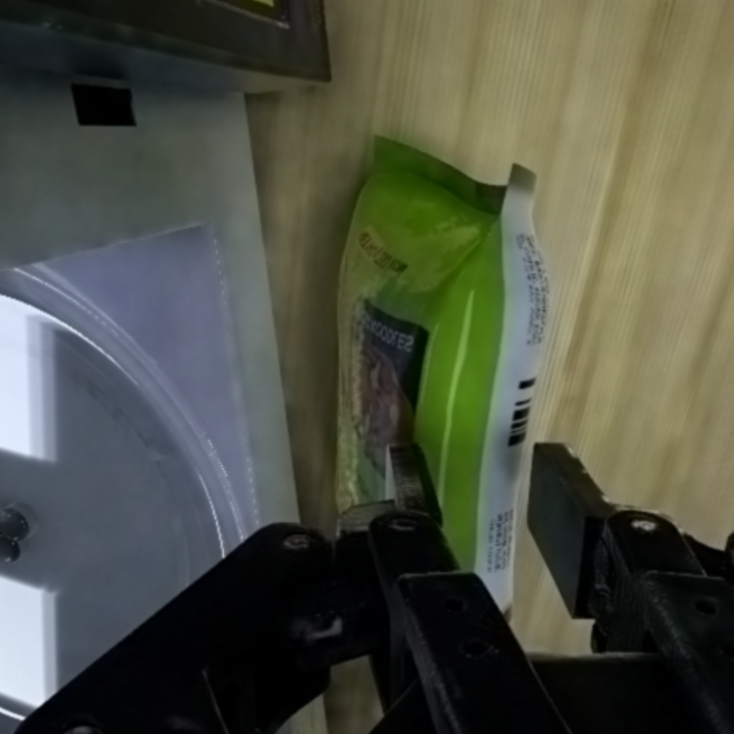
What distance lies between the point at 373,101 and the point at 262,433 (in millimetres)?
123

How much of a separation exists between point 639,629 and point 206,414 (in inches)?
7.02

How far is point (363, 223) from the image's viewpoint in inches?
9.41

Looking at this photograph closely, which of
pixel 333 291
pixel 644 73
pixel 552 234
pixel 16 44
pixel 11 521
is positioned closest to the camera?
pixel 16 44

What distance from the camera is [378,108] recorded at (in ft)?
0.835

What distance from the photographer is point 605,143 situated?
239 millimetres

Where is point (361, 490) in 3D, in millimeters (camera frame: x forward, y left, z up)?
(212, 2, -36)

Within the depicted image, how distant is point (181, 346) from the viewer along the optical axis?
247 millimetres

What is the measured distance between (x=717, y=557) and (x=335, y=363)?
7.09 inches

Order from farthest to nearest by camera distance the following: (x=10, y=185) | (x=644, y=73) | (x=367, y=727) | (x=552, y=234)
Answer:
(x=367, y=727) > (x=552, y=234) > (x=644, y=73) > (x=10, y=185)

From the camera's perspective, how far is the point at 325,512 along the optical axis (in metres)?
0.308

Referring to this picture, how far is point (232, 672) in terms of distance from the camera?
0.313 ft

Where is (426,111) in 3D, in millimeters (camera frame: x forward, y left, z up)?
(251, -20, 87)

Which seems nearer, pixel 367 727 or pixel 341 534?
pixel 341 534

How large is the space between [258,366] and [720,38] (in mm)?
177

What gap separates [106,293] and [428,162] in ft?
0.387

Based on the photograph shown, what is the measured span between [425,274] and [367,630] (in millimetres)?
88

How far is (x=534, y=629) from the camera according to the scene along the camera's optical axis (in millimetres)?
297

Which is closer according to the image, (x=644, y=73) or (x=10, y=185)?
(x=10, y=185)

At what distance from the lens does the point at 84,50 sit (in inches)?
5.31

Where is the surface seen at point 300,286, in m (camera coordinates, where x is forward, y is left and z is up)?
(0.282, 0.026, 0.031)

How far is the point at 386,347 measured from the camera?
0.182 metres

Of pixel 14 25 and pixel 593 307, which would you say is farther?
pixel 593 307
